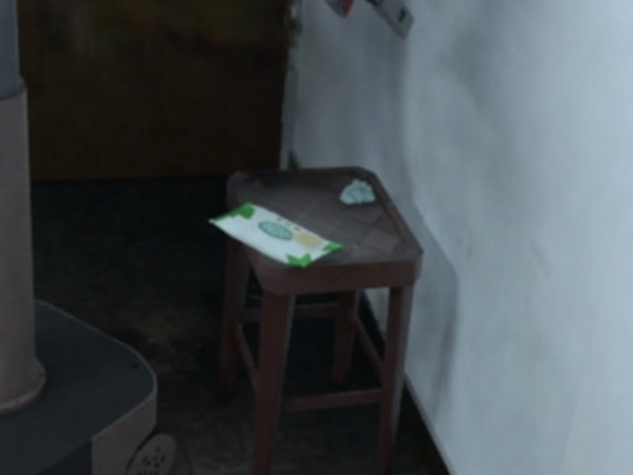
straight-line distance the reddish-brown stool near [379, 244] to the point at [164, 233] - 1.10 metres
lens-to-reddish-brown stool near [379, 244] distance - 2.58 metres
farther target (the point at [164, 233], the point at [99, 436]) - the point at [164, 233]
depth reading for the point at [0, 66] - 2.23 metres
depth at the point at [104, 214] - 3.62 metres
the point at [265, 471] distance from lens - 2.72 metres
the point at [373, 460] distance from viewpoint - 2.86 metres
